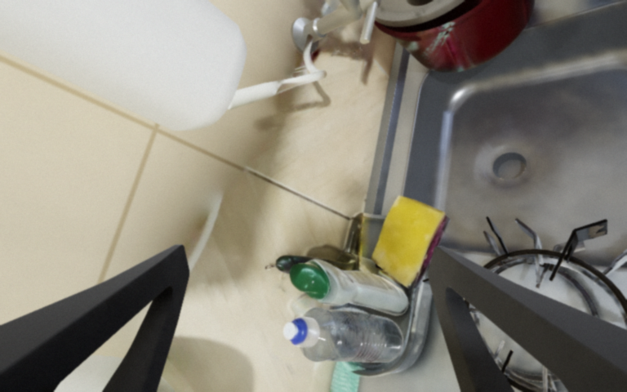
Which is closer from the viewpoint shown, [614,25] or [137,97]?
[137,97]

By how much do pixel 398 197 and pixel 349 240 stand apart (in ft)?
0.401

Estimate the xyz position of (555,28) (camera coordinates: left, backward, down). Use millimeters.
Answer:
(-404, -536, -279)

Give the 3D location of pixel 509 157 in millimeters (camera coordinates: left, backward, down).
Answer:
(-383, -627, -76)

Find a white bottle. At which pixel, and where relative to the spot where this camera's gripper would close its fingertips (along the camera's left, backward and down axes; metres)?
(354,287), offset (-0.051, -0.269, 0.088)

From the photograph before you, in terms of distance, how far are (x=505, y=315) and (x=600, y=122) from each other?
64.1 cm

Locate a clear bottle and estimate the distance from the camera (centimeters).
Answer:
(352, 343), 38.6 centimeters

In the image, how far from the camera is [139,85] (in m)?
0.248

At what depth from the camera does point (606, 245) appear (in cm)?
47.7

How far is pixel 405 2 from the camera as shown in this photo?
0.517 metres

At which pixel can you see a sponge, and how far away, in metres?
(411,235), 0.479 metres

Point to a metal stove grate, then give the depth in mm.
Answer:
[577,285], 396 mm

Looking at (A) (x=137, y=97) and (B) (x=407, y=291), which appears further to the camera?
(B) (x=407, y=291)

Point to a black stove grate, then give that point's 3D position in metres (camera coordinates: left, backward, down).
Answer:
(571, 242), at (-0.260, -0.323, 0.047)

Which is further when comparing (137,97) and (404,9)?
(404,9)

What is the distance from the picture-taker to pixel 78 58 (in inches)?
8.83

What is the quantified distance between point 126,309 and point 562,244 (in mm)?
467

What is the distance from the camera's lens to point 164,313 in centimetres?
10.1

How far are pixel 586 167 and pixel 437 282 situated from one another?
580mm

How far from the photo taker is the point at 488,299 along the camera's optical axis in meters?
0.083

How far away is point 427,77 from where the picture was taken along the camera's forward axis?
664 mm

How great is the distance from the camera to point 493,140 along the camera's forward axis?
638 mm
